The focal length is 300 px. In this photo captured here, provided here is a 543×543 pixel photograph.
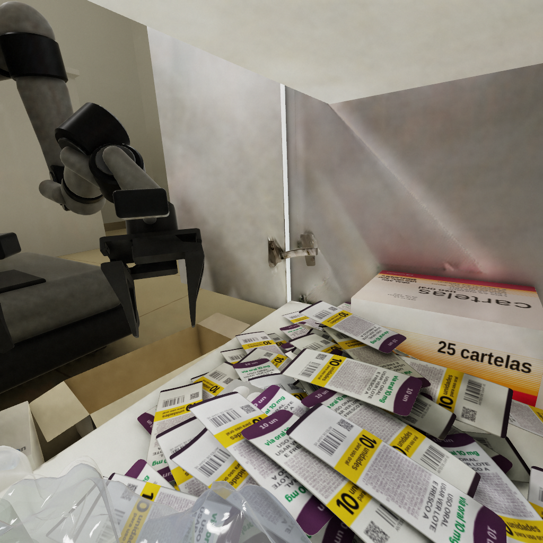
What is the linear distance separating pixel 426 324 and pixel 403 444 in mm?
151

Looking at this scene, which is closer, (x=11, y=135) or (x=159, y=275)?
(x=159, y=275)

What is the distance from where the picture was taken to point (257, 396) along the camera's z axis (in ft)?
0.779

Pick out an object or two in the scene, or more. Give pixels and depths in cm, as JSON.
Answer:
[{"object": "loose blister pack", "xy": [371, 388], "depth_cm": 22.2}]

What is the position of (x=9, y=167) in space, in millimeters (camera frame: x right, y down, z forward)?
(-1302, -517, 1513)

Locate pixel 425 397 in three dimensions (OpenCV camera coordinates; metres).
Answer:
(0.118, 0.096, 0.233)

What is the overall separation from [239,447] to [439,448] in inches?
4.83

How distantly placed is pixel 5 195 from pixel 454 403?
2.001 metres

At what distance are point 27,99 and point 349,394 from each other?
705 mm

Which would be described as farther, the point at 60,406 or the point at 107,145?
the point at 60,406

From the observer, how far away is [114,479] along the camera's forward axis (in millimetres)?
200

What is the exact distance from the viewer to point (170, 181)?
672mm

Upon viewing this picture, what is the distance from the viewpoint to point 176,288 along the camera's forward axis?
108.7 centimetres

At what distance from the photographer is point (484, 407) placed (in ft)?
0.721

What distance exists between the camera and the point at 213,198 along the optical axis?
596 mm

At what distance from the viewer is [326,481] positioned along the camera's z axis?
15.0 cm

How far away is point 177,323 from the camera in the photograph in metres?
0.806

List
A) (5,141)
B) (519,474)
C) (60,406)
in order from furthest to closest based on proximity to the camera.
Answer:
(5,141) → (60,406) → (519,474)
